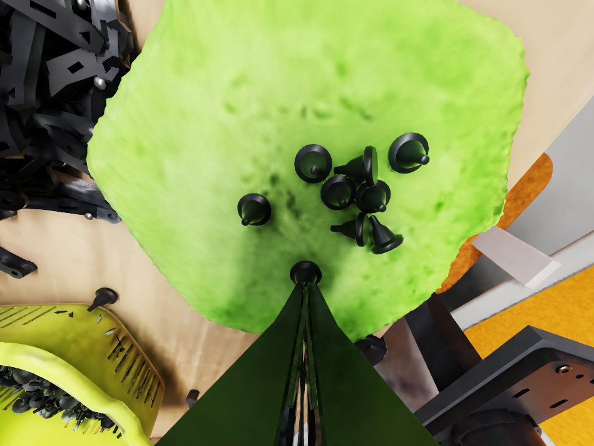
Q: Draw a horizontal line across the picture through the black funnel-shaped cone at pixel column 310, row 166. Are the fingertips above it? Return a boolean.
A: False.
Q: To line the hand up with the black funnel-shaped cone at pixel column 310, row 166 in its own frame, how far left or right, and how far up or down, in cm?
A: You'd move 0.2 cm to the right and 5.6 cm up.
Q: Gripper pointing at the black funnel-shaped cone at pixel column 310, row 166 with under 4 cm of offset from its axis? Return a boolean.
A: False
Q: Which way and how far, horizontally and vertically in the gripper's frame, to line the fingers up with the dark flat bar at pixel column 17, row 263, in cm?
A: To line the gripper up with the dark flat bar at pixel column 17, row 263 in its own frame, it should move 20.6 cm to the left and 2.0 cm down.
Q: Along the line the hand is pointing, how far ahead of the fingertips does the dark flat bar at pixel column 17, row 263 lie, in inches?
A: Something like 1.9 in.
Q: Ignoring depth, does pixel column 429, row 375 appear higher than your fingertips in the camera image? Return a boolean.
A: False.
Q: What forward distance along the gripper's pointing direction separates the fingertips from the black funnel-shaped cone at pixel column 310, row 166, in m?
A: It's 0.007 m.
